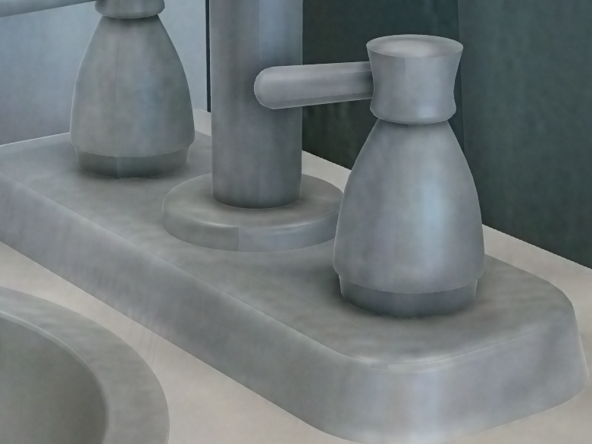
### From the camera, how far is pixel 404,439, in cm?
32.8cm

### For this image, determine the depth of the tap handle located at 418,192. I need it in cm.
33.7cm

### Tell me the distance from the viewpoint to pixel 170,224. I need it in cm.
38.5cm

### Would pixel 124,122 be farther from the viewpoint than pixel 273,379? True or false?
True

### Between pixel 2,359 and pixel 538,79, which is nearer the lens?
Pixel 2,359

### How much is the distance from pixel 170,224 to pixel 61,230, in cm?
3.2cm

